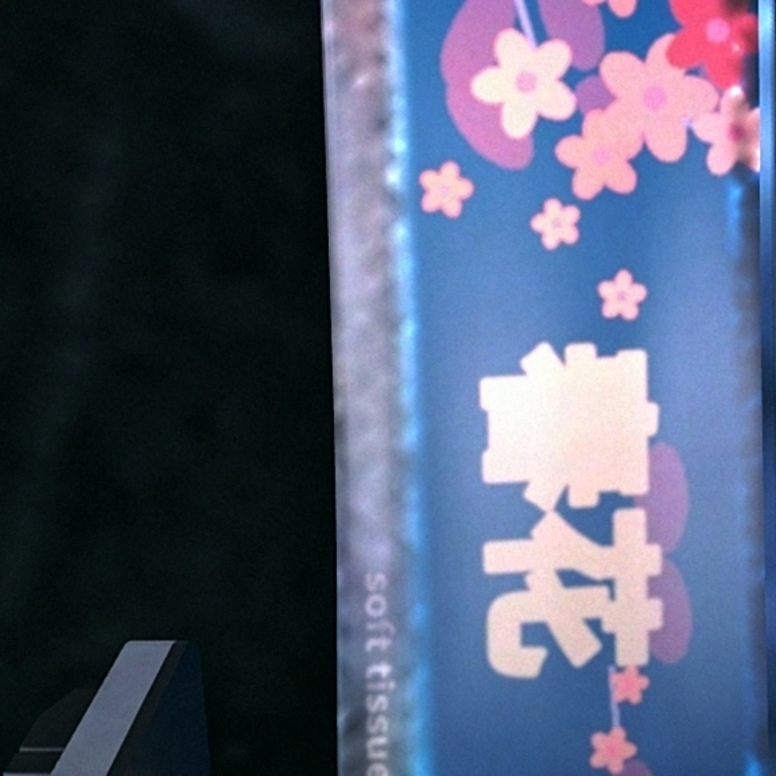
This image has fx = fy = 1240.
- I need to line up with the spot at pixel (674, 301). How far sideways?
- right by 12 mm
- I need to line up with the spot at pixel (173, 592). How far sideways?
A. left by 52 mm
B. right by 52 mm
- A.
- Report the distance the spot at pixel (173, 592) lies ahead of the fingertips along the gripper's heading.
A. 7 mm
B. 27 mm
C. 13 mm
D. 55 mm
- B.
